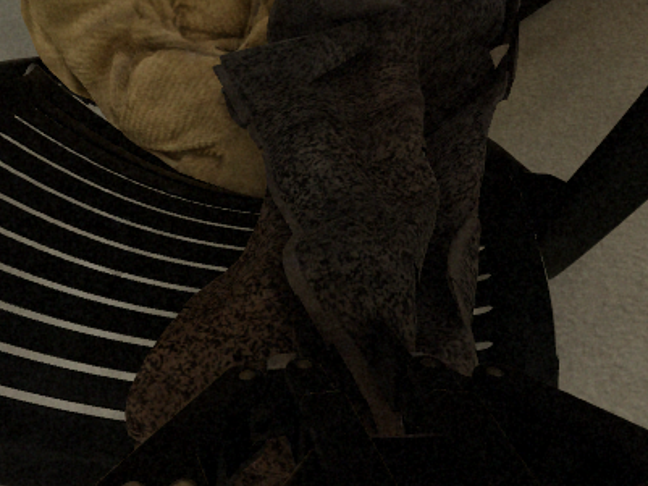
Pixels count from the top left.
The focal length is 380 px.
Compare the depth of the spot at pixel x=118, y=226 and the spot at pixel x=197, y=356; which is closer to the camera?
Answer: The spot at pixel x=197, y=356
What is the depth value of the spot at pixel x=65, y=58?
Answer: Approx. 36.0 centimetres
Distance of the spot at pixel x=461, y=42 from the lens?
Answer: Approx. 30.3 centimetres
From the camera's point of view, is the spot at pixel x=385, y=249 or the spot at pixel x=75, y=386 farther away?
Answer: The spot at pixel x=75, y=386
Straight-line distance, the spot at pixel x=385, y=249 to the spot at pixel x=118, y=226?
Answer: Approx. 23.7 centimetres
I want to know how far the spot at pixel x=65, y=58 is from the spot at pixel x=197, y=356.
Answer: Approx. 36.0 centimetres
